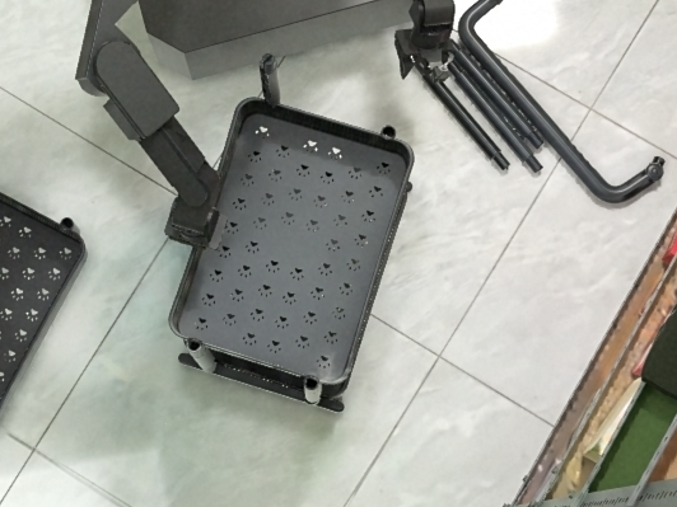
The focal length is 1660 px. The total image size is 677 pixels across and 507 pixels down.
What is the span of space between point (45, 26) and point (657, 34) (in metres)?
1.290

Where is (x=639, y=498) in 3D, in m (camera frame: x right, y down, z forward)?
(0.355, 0.291, 1.985)

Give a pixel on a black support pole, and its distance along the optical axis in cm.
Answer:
(458, 107), 347.7 cm

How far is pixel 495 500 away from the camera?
3.376 m

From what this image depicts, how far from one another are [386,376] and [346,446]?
0.541 ft

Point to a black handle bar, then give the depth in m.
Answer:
(540, 114), 3.468 m

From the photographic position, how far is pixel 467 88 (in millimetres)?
3486

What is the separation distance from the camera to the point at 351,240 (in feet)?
10.209

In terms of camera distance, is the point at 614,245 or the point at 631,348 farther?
the point at 614,245

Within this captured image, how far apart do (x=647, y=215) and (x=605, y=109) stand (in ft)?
0.779

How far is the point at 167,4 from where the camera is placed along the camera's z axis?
3.292 m

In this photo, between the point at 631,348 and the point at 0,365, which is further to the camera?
the point at 0,365

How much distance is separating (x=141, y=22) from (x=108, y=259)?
1.697 ft

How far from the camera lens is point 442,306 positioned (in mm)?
3438

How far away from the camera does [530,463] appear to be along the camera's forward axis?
11.118 ft

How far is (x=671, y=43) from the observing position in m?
3.530

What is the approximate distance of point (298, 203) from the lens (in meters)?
3.121

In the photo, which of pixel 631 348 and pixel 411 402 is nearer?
pixel 631 348

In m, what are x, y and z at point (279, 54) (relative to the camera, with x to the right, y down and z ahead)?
(-0.124, -0.416, 3.468)
